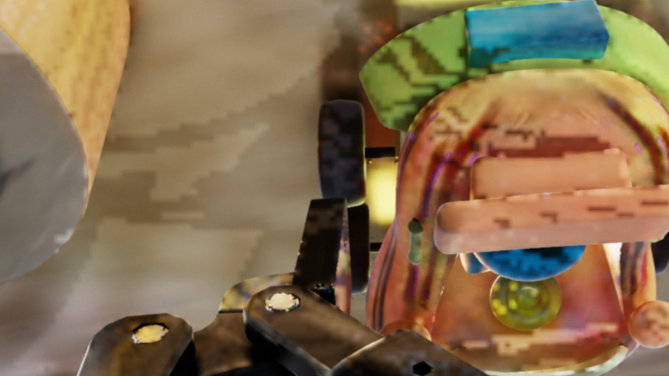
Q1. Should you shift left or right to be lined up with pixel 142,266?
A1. left

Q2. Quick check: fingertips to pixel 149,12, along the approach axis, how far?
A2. about 3.0 cm

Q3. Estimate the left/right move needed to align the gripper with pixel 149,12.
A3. left by 9.1 cm

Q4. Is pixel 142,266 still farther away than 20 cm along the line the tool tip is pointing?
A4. no

